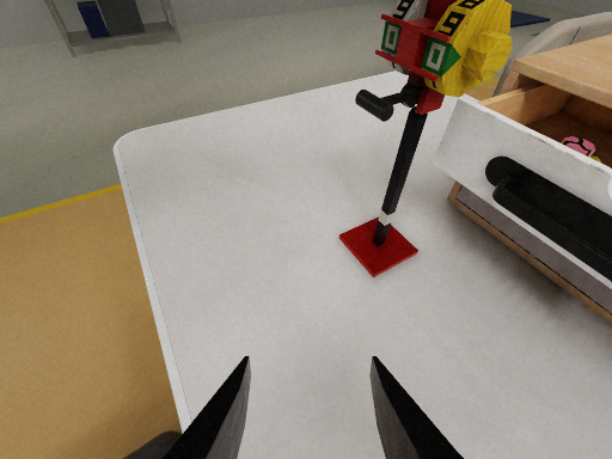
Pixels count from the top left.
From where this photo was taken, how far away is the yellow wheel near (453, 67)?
8.2in, roughly.

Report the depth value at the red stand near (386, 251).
Estimated at 15.6in.

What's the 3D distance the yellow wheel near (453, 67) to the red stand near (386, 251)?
It comes to 9.3in.

